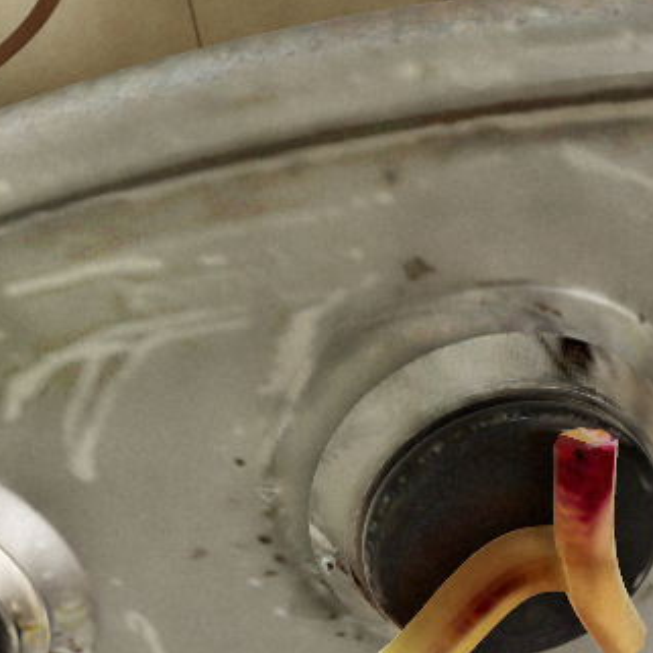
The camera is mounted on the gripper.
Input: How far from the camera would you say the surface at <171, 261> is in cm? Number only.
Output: 20.6
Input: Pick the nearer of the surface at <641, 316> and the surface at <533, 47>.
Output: surface at <533, 47>
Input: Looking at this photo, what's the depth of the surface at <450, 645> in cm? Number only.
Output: 19.3
